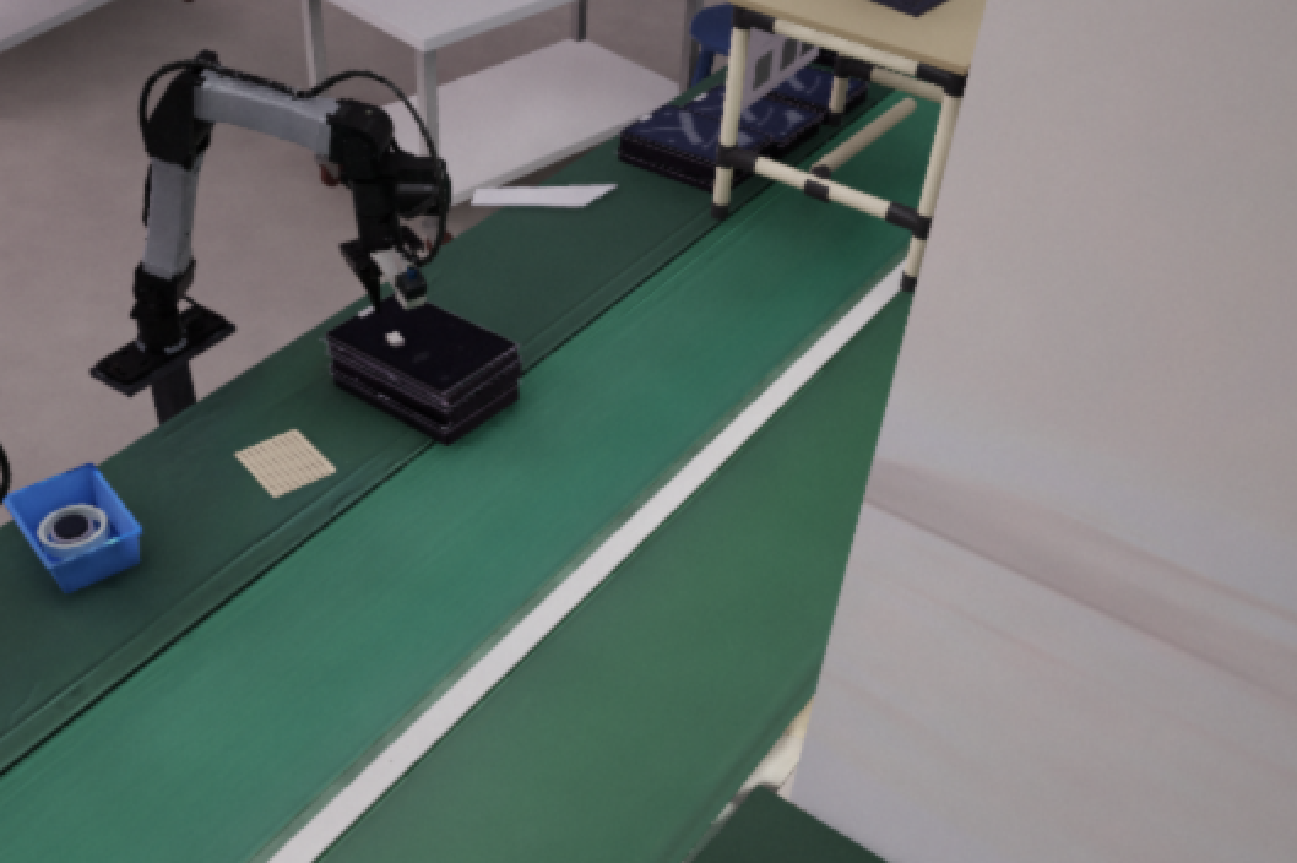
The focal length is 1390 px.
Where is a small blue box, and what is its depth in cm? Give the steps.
Position in the image: (40, 496)
Edge pixels: (37, 552), (119, 497)
Size in the image = sqrt((119 - 37)**2 + (552 - 497)**2) = 99 px
Physical size ~ 12.6 cm
Depth = focal length * physical size / size in the image = 1390 * 12.6 / 99 = 176.9 cm
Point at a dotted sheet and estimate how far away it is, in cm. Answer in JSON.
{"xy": [273, 462], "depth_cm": 191.6}
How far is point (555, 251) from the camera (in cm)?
235.2
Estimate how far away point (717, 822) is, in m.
1.512
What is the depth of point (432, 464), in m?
1.925
